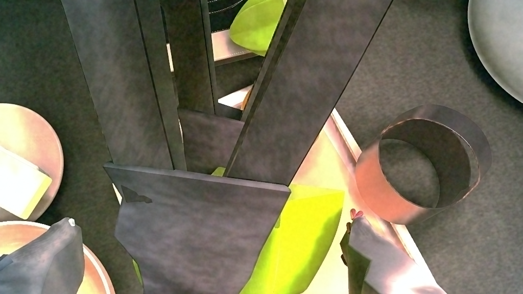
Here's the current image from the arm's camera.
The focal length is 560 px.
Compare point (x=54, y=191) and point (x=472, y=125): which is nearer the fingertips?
point (x=472, y=125)

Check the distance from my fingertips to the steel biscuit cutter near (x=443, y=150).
about 255 millimetres

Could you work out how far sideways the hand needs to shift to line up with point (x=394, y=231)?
right 91 millimetres

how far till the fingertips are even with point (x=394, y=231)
about 129 millimetres

